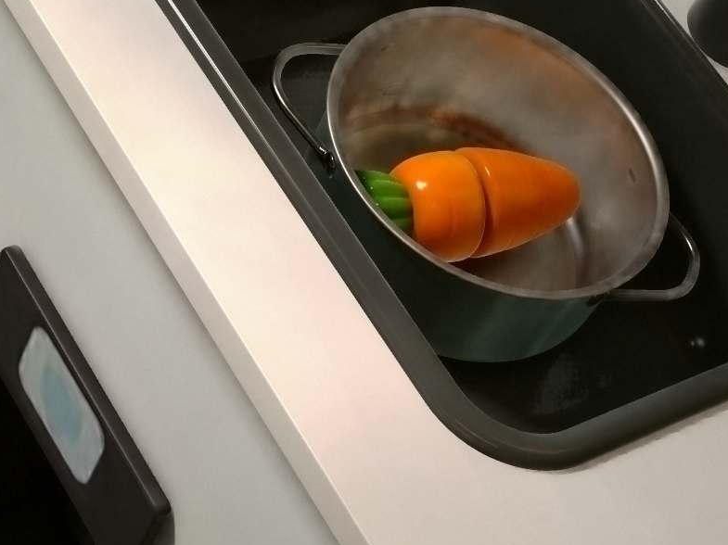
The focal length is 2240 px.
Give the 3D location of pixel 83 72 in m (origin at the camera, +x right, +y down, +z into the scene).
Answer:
(-0.084, -0.060, 0.668)

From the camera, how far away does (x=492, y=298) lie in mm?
697

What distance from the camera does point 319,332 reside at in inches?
25.22

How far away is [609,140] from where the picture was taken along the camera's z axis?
2.514 feet

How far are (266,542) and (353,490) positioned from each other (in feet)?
0.207

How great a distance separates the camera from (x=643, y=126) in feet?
2.478

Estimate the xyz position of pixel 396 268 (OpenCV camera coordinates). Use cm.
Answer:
(1.0, -0.1, 70.0)

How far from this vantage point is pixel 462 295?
697 millimetres

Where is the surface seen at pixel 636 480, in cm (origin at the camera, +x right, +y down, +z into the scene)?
(7.9, 6.0, 65.0)

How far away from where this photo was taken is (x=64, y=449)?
2.437 feet

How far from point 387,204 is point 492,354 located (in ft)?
0.195

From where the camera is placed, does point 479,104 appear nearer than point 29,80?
No

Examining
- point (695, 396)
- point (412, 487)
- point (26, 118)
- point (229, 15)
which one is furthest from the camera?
point (229, 15)

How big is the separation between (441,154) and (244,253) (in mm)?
112

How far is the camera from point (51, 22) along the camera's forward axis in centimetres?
67.5

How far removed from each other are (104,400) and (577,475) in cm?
16.4

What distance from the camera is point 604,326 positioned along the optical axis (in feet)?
2.518

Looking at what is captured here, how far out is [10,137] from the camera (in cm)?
73.0

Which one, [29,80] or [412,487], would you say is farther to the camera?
[29,80]

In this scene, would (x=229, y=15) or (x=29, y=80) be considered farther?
(x=229, y=15)

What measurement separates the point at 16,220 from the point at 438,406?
0.181 meters

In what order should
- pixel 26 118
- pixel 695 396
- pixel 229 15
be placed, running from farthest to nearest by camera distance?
pixel 229 15 → pixel 26 118 → pixel 695 396
